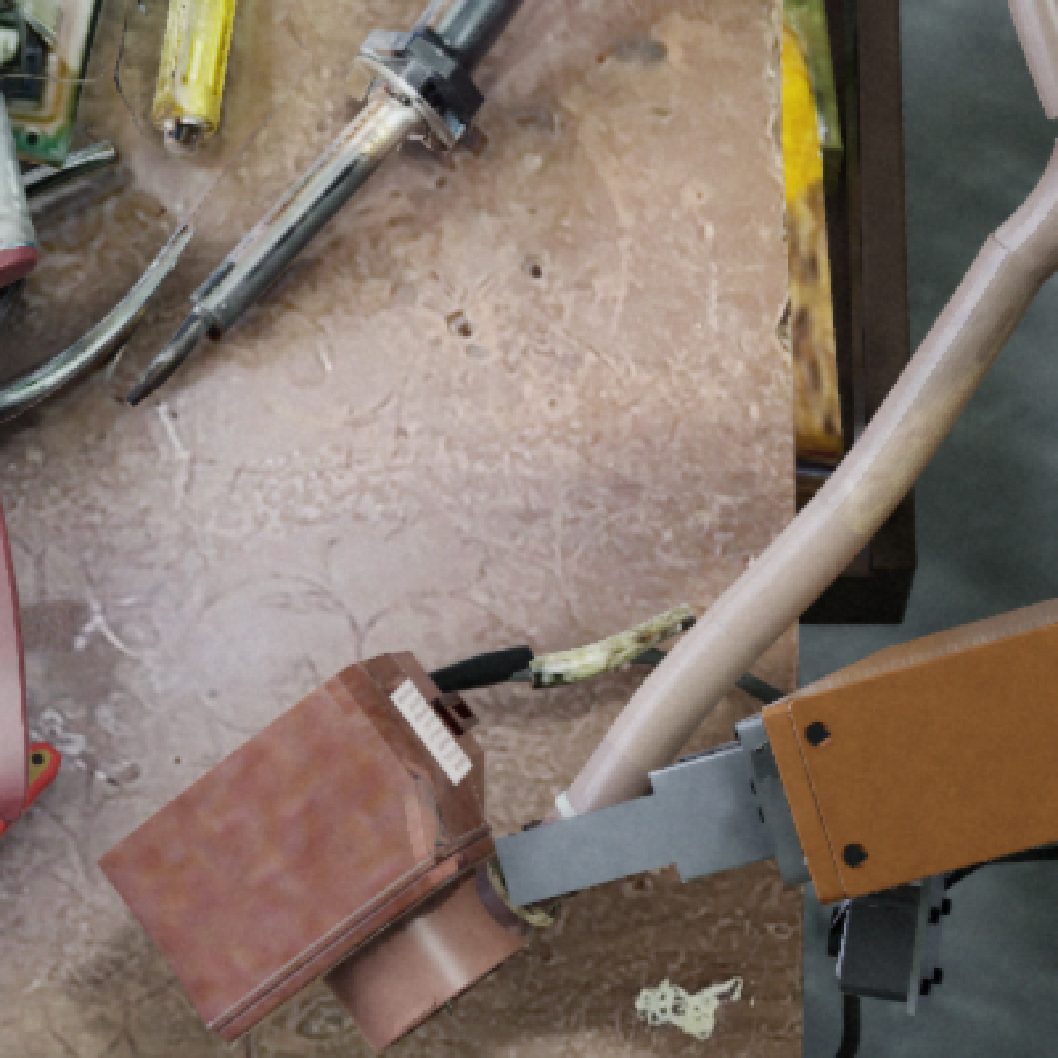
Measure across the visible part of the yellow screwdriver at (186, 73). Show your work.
True span ≈ 1.7 cm
Opposite edges: (158, 69), (224, 79)
Span in pixels = √((224 − 158)² + (79 − 69)²) = 67 px
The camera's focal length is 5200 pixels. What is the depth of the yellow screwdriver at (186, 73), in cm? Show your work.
Depth = focal length × true span / span in pixels = 5200 × 1.7 / 67 = 131.9 cm
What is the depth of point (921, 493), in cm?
217.4
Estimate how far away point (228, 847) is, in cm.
117.8
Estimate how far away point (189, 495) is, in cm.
132.2
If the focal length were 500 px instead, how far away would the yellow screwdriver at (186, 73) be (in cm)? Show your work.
Depth = focal length × true span / span in pixels = 500 × 1.7 / 67 = 12.7 cm
